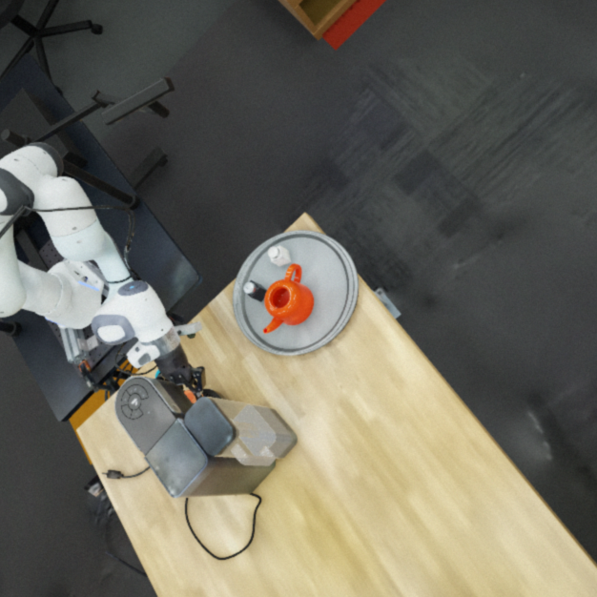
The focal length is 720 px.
Q1. Distance, the water tank lid at pixel (x=210, y=417) to the spot at pixel (x=368, y=360) (centimetres)? Round it. Just the number.
A1. 42

Q2. Which is closest to the camera between the transparent container at pixel (x=251, y=441) and the orange teapot at pixel (x=286, y=293)?
A2. transparent container

Q3. depth of the water tank lid at pixel (x=210, y=417)
[centimetres] Round it. Just the number.
A3. 151

